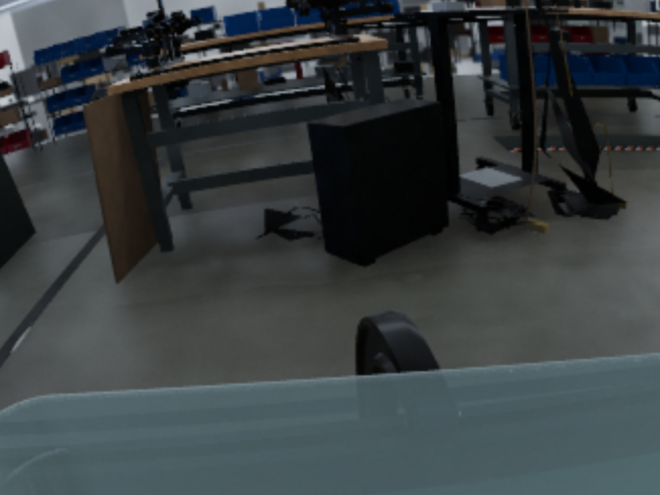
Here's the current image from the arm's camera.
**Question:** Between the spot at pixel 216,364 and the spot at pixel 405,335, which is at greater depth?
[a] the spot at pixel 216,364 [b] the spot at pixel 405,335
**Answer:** a

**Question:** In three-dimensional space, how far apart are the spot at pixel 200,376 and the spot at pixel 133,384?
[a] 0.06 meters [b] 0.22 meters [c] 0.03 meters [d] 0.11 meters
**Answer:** b

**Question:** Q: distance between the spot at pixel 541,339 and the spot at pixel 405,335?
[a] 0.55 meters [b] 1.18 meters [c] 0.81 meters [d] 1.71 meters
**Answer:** d

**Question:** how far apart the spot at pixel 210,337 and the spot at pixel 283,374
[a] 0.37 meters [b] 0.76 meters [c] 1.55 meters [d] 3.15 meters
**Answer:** a

